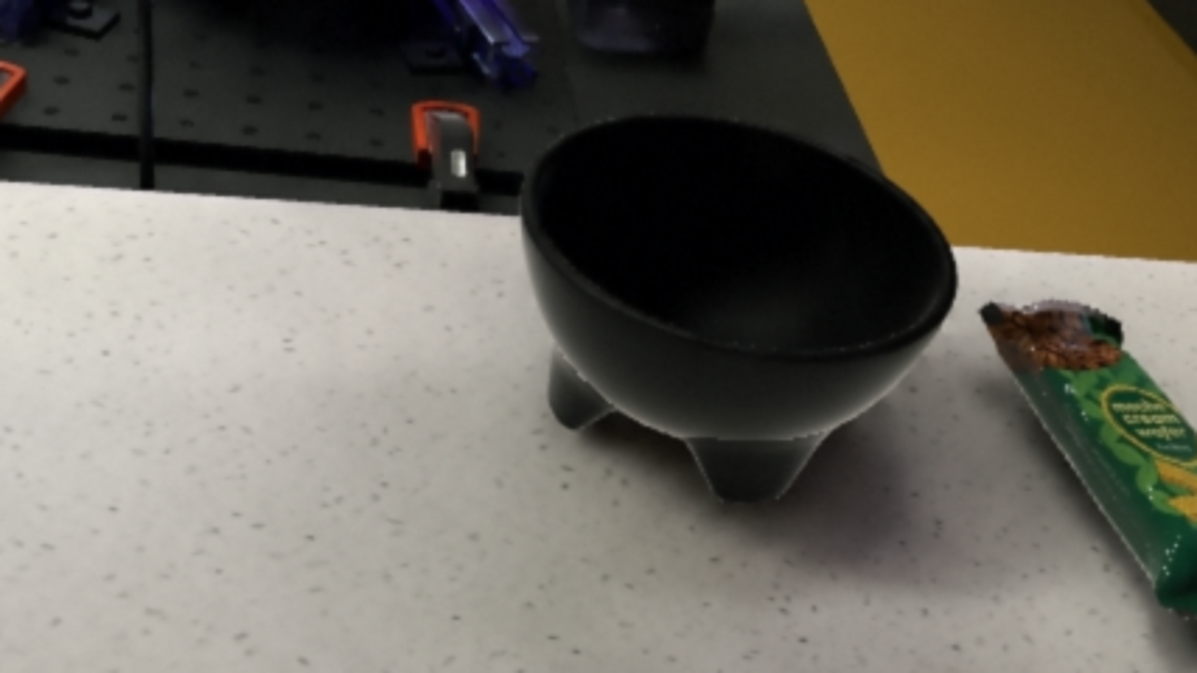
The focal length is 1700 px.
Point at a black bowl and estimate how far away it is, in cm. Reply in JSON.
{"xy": [699, 267], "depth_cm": 51.8}
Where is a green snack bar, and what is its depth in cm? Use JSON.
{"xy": [1136, 422], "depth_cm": 49.0}
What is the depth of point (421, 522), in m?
0.430
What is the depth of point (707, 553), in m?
0.442
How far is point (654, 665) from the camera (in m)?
0.405
